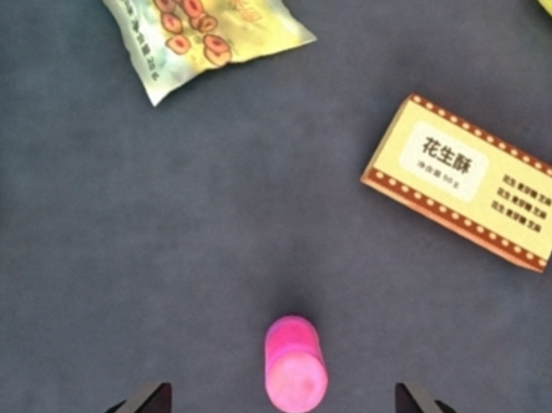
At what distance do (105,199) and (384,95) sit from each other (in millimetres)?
192

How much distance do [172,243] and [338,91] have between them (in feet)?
0.479

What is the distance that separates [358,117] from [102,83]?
16.6cm

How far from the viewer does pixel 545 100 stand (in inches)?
8.42

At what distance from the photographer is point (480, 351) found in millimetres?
201

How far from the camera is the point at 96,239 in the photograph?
209mm

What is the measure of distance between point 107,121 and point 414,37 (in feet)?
0.696

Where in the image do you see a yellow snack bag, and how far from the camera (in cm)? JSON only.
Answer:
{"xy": [167, 35], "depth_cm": 20.4}

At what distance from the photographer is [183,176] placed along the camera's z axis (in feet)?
0.695

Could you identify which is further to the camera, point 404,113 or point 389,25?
point 389,25

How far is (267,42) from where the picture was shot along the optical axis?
0.696 feet

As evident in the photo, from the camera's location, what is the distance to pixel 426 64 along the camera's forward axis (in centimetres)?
21.7

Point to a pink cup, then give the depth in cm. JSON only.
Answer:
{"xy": [292, 385], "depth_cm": 14.8}

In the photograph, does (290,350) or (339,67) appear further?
(339,67)

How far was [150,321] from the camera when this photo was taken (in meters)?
0.205

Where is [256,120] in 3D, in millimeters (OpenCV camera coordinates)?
(-11, -57, 214)

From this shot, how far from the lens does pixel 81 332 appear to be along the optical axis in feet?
0.671

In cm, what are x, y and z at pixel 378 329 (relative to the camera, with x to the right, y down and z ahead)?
(6.6, 7.8, 20.3)

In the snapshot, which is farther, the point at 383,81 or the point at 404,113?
the point at 383,81
